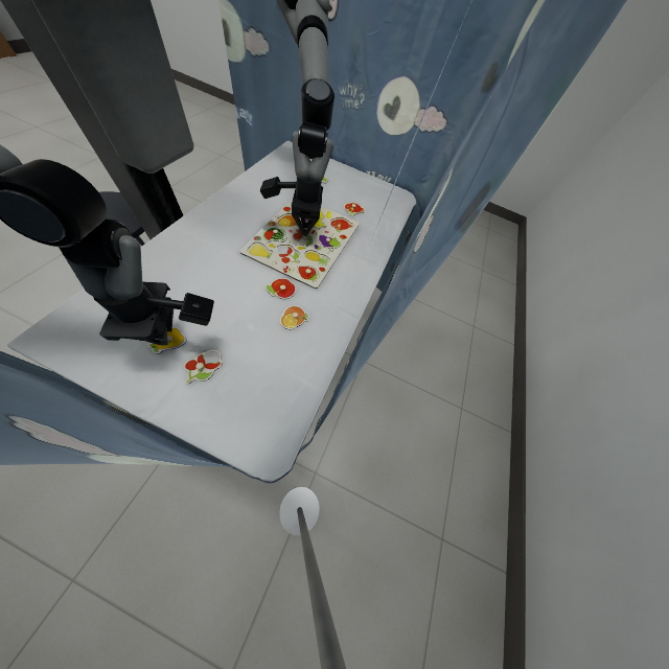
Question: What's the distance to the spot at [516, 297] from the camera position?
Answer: approximately 70.5 inches

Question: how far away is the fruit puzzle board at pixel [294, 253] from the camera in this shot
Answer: approximately 24.8 inches

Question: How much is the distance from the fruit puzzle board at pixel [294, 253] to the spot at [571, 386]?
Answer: approximately 53.8 inches

